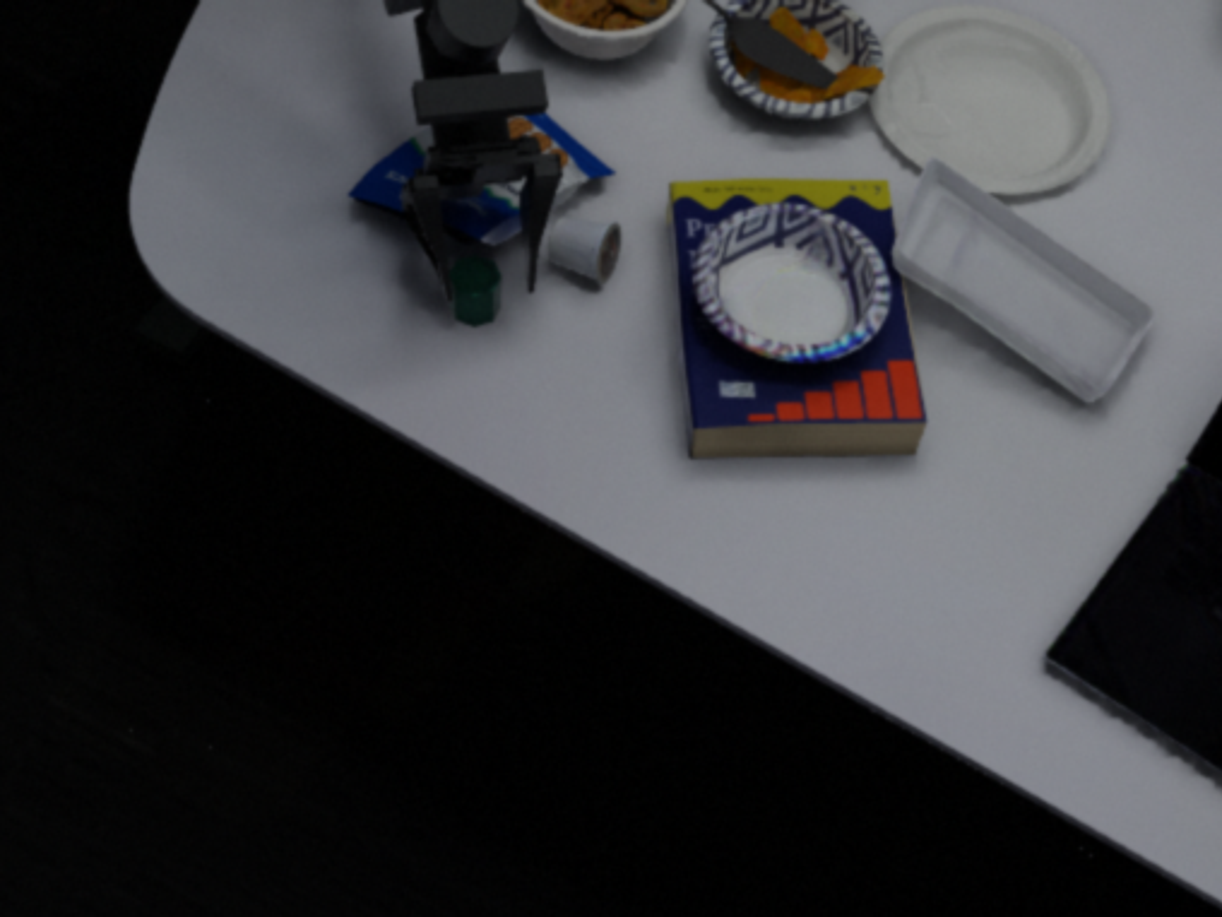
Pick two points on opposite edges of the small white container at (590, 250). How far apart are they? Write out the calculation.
Actual span: about 5.5 cm
Edge pixels: (548, 247), (618, 253)
Span in the image = sqrt((618 - 548)^2 + (253 - 247)^2) = 70 px
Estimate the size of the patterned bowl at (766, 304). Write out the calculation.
Actual span: about 15.3 cm
Edge pixels: (693, 282), (890, 282)
Span in the image = 890 - 693 = 197 px
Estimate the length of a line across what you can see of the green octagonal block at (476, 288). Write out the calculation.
Actual span: about 5.5 cm
Edge pixels: (476, 255), (476, 326)
Span in the image = 326 - 255 = 71 px
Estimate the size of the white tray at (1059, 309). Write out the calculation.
Actual span: about 22.0 cm
Edge pixels: (907, 207), (1128, 360)
Span in the image = sqrt((1128 - 907)^2 + (360 - 207)^2) = 269 px
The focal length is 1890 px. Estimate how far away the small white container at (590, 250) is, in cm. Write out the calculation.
Distance from the camera = focal length * actual span / span in the image = 1890 * 5.5 / 70 = 148.5 cm
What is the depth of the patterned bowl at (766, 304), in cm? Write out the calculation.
Distance from the camera = focal length * actual span / span in the image = 1890 * 15.3 / 197 = 146.8 cm
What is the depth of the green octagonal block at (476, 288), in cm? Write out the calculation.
Distance from the camera = focal length * actual span / span in the image = 1890 * 5.5 / 71 = 146.4 cm
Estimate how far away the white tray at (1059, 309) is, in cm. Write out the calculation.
Distance from the camera = focal length * actual span / span in the image = 1890 * 22.0 / 269 = 154.6 cm
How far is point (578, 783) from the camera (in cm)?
209.9
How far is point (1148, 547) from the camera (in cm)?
146.4
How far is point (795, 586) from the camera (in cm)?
141.2
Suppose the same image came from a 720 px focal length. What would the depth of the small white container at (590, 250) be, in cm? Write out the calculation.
Distance from the camera = focal length * actual span / span in the image = 720 * 5.5 / 70 = 56.6 cm
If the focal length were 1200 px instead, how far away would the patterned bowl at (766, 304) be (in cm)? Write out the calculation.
Distance from the camera = focal length * actual span / span in the image = 1200 * 15.3 / 197 = 93.2 cm
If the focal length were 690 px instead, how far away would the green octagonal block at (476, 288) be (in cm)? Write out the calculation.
Distance from the camera = focal length * actual span / span in the image = 690 * 5.5 / 71 = 53.5 cm
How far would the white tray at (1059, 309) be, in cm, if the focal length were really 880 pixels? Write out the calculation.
Distance from the camera = focal length * actual span / span in the image = 880 * 22.0 / 269 = 72.0 cm
